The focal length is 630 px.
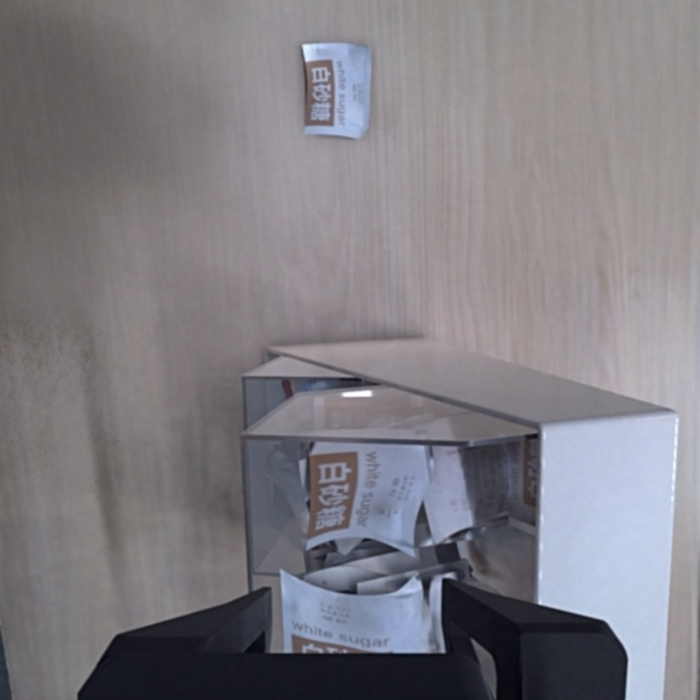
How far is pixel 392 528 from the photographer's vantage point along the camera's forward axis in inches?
10.82

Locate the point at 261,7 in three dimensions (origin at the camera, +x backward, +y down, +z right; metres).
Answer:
(-0.423, -0.229, -0.059)

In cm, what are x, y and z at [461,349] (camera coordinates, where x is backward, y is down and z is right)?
(-42.5, 0.0, 7.5)

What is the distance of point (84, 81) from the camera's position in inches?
15.69

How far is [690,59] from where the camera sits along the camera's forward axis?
0.53m

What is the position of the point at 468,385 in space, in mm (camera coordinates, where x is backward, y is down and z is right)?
(-311, 17, 58)

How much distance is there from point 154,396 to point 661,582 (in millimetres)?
323

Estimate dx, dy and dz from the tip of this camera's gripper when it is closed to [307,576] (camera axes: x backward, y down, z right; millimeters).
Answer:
(-99, 27, -22)

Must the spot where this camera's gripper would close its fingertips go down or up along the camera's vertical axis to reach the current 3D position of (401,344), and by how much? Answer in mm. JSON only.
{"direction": "up", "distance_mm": 81}

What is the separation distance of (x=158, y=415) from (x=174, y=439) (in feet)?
0.07

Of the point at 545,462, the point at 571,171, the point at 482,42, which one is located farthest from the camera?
the point at 571,171

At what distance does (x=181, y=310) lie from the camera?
0.43m

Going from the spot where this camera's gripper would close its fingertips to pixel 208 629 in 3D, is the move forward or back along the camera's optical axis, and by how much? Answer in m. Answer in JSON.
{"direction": "back", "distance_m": 0.067}

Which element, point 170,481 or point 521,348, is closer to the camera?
point 170,481

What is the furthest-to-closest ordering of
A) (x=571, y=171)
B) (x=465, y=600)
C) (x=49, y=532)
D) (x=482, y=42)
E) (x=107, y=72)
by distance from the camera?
(x=571, y=171) → (x=482, y=42) → (x=49, y=532) → (x=107, y=72) → (x=465, y=600)

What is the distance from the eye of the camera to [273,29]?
0.43 meters

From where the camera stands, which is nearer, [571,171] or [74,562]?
[74,562]

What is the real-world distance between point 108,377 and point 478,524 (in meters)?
0.27

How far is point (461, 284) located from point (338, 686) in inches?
16.12

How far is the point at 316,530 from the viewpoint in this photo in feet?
0.92

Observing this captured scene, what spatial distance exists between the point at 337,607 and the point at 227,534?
0.20 meters

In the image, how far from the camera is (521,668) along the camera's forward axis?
11.6 centimetres

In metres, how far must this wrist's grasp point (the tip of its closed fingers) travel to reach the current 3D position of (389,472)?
0.08

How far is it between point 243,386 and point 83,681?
257 millimetres

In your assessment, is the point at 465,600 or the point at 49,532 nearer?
the point at 465,600

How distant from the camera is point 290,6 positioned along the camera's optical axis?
0.43 metres

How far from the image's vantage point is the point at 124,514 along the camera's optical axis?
442mm
